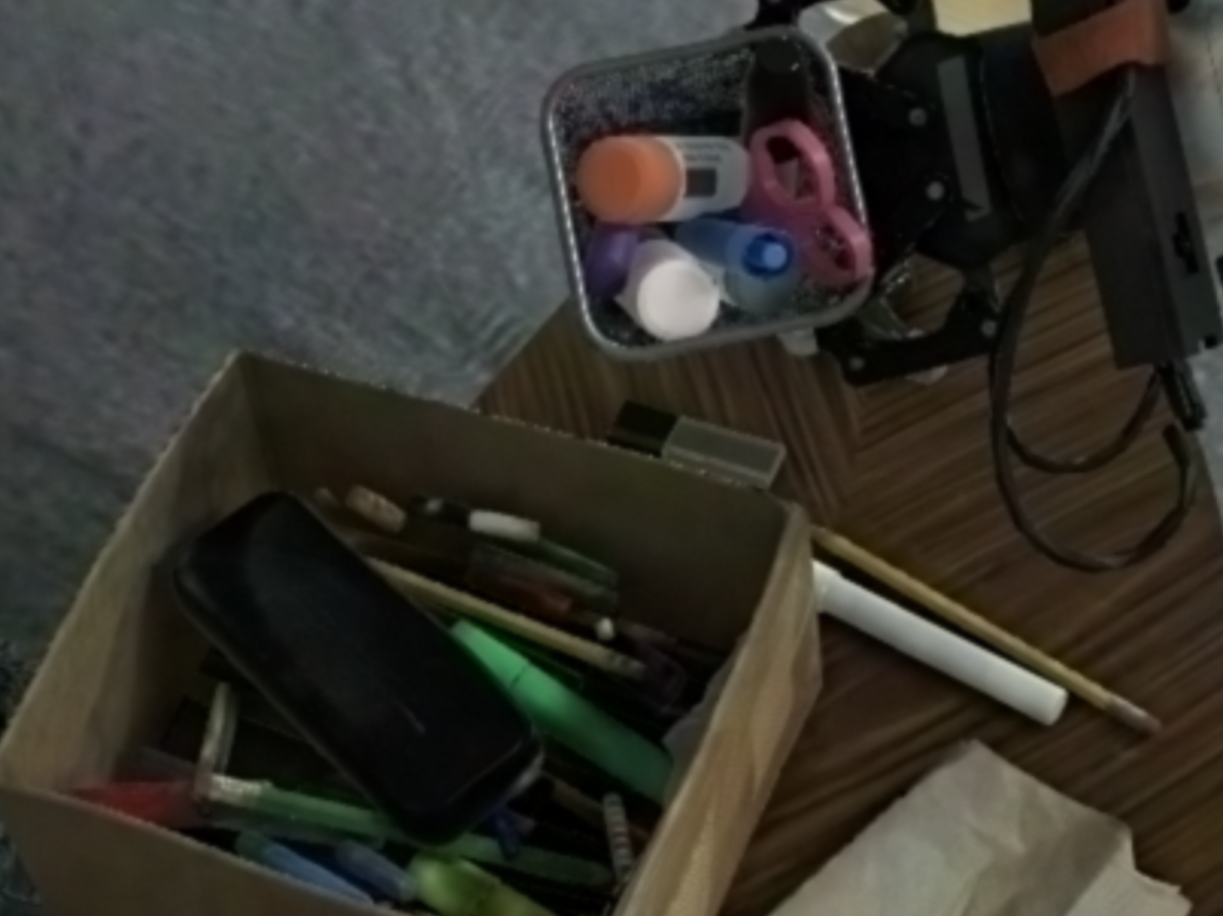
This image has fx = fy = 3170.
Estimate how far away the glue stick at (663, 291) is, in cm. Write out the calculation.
Actual size ≈ 2.8 cm
Endpoints: (640, 324), (692, 254)
Size in pixels = √((692 − 640)² + (324 − 254)²) = 87 px
Depth = focal length × actual size ÷ size in pixels = 3170 × 2.8 ÷ 87 = 102.0 cm
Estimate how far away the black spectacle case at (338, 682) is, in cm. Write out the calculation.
Actual size ≈ 6.1 cm
Endpoints: (294, 727), (418, 603)
Size in pixels = √((418 − 294)² + (727 − 603)²) = 175 px
Depth = focal length × actual size ÷ size in pixels = 3170 × 6.1 ÷ 175 = 110.5 cm
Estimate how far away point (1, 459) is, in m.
1.82
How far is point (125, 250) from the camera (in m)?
1.93
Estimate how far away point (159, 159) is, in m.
1.99
